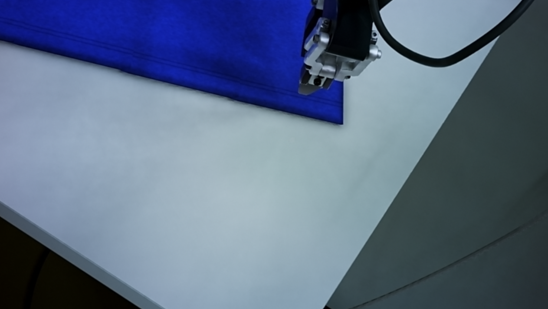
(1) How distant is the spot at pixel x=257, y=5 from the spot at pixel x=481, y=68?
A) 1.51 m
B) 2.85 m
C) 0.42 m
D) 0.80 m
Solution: C
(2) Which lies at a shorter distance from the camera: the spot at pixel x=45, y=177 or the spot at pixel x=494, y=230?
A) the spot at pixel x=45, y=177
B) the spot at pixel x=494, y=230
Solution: A
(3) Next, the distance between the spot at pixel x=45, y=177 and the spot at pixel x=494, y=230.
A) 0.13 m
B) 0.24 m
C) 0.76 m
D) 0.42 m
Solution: C
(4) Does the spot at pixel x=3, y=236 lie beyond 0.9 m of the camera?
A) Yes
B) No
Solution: A
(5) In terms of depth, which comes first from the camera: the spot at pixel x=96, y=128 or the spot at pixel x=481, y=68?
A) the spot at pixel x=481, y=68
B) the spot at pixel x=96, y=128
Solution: B
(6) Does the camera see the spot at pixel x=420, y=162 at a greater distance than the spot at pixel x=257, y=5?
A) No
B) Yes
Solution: B
